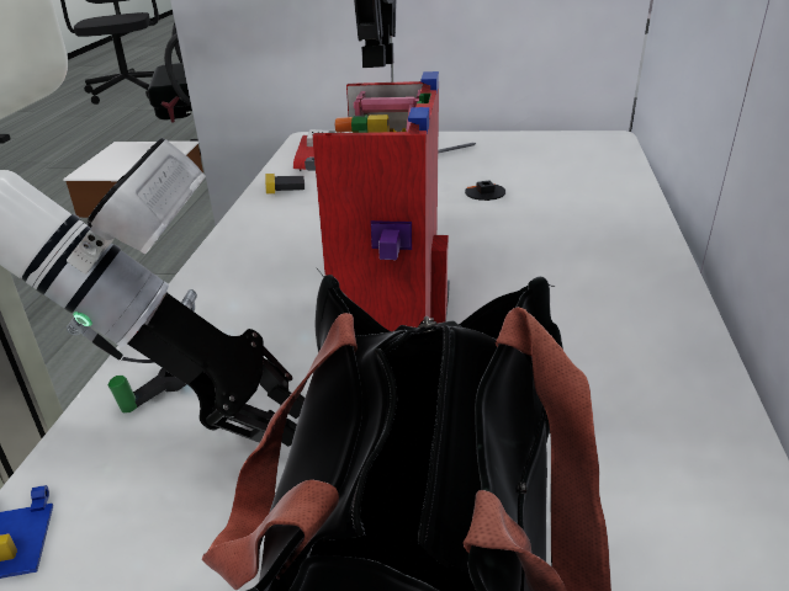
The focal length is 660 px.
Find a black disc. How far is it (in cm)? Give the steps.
Position in the image: (478, 190)
Edge pixels: (464, 190), (505, 190)
Size in pixels = 505 - 464 = 41 px
Real size ≈ 5.6 cm
Depth = focal length * real size / size in pixels = 660 * 5.6 / 41 = 90.1 cm
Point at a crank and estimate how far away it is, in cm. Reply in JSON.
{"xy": [151, 389], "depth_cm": 60.1}
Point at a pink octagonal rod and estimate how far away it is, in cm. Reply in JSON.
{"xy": [375, 105], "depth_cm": 59.4}
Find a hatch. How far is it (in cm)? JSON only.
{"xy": [15, 542], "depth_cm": 47.7}
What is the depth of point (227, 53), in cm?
122.4
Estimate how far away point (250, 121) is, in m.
1.285
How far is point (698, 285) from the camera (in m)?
0.693
